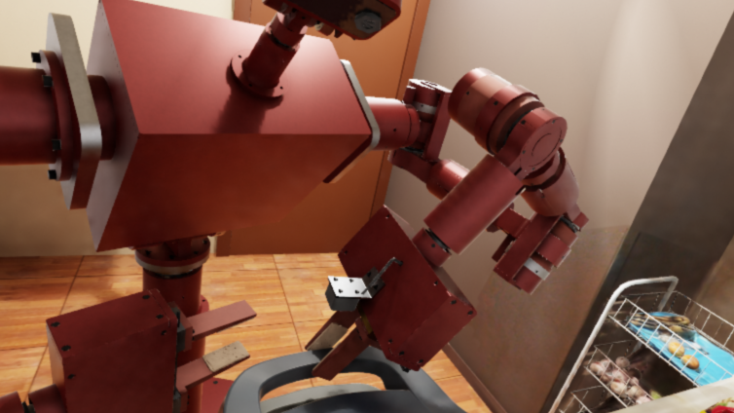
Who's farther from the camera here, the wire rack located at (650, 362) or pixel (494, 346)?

pixel (494, 346)

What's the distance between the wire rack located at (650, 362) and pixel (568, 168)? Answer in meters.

1.28 m

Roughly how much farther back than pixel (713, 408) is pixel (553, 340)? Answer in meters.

0.93 m

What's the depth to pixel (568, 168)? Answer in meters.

0.45 m

